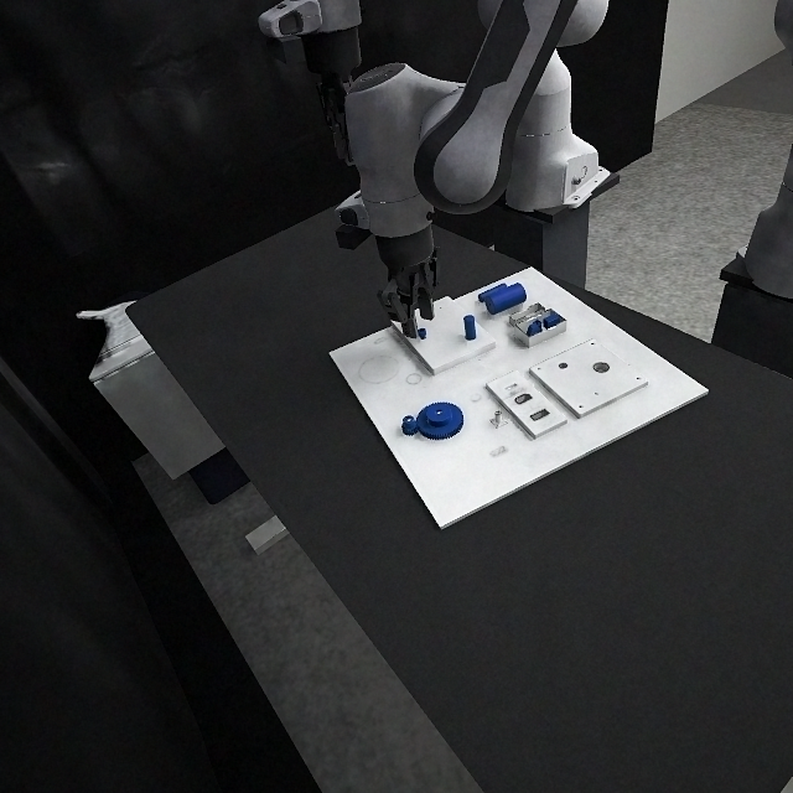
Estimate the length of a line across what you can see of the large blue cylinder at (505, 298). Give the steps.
True size ≈ 6.6 cm
Opposite edges: (485, 307), (525, 290)
Size in the image = √((525 - 485)² + (307 - 290)²) = 43 px
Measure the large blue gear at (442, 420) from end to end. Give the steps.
True size ≈ 6.2 cm
Opposite edges: (416, 420), (463, 420)
Size in the image = 463 - 416 = 47 px
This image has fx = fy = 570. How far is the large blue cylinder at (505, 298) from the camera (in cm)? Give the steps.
Depth = focal length × true size / size in the image = 570 × 6.6 / 43 = 87.5 cm
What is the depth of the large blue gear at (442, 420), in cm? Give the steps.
Depth = focal length × true size / size in the image = 570 × 6.2 / 47 = 75.2 cm
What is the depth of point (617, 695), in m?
0.495
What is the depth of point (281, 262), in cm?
118.5
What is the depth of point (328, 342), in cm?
94.9
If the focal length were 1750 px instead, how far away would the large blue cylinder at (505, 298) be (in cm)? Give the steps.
Depth = focal length × true size / size in the image = 1750 × 6.6 / 43 = 268.6 cm
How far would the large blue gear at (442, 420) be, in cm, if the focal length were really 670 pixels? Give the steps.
Depth = focal length × true size / size in the image = 670 × 6.2 / 47 = 88.4 cm
